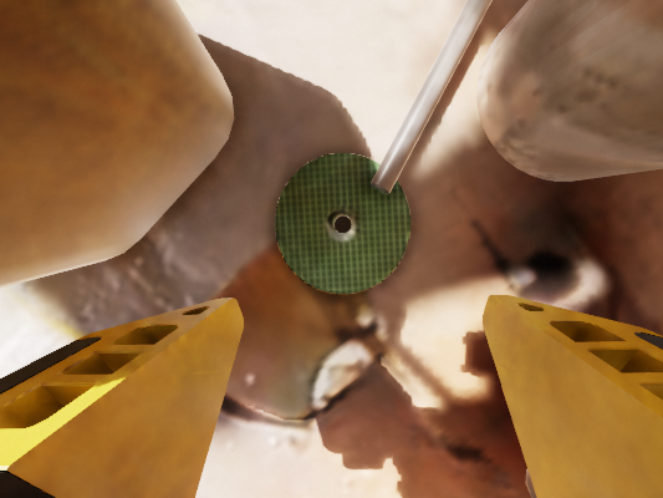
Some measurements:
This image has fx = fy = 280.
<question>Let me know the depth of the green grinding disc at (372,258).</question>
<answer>146 mm</answer>
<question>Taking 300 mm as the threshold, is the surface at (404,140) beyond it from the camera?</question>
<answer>no</answer>
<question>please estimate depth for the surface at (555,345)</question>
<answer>58 mm</answer>
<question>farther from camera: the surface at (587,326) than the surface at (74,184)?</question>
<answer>no</answer>
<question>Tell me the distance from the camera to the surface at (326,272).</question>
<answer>149 mm</answer>
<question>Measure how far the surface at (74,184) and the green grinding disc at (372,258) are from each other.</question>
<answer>116 mm</answer>
